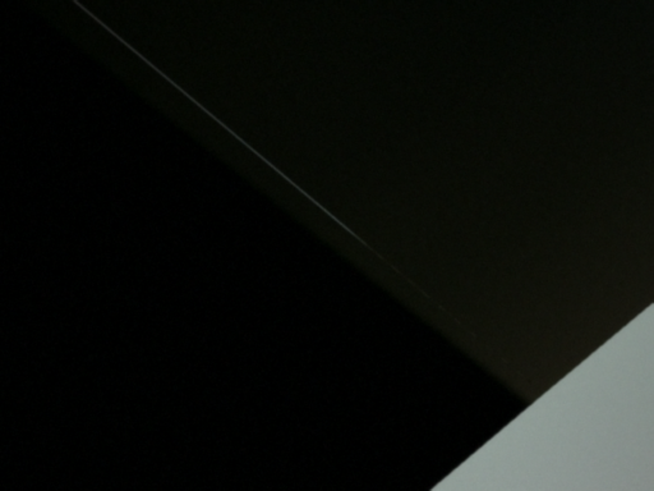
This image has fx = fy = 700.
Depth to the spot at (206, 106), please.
87.7 centimetres

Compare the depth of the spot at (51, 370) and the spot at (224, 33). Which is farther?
the spot at (51, 370)

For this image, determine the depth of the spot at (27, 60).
76.4 centimetres

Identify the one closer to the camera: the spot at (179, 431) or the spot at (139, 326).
the spot at (139, 326)

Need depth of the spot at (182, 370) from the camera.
113.0 centimetres

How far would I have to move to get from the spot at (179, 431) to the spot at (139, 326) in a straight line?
26.6 centimetres

